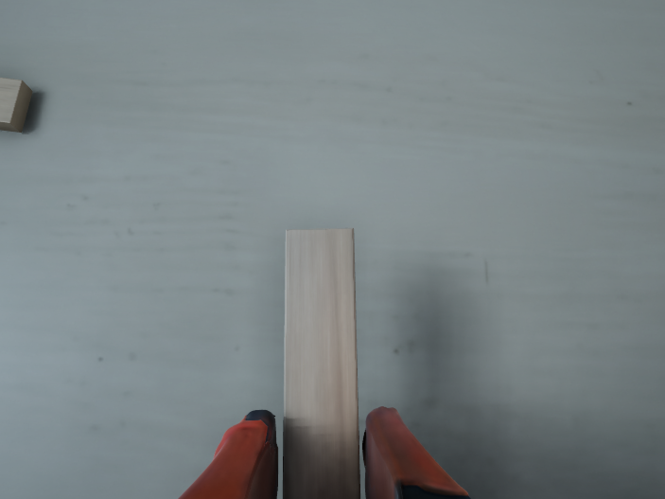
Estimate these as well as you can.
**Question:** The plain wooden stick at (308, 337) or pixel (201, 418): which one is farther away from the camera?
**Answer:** pixel (201, 418)

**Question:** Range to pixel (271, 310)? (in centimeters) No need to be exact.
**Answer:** 17 cm

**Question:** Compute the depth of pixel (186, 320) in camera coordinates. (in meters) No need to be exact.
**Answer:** 0.17 m

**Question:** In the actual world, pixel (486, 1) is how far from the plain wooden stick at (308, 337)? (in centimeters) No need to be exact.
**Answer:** 16 cm

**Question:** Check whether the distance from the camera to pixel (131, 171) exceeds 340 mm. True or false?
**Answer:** false

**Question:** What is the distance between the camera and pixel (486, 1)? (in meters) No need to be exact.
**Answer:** 0.21 m

